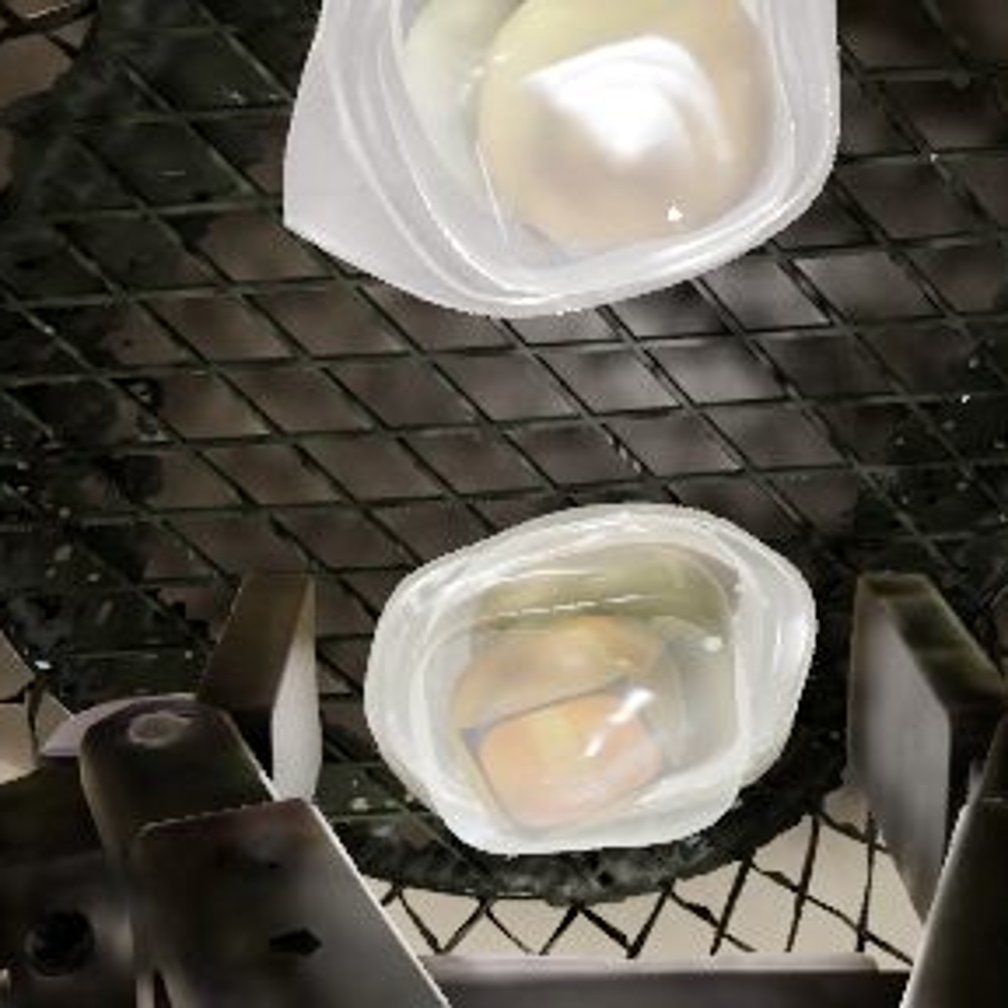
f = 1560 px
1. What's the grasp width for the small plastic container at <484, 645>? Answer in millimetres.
46
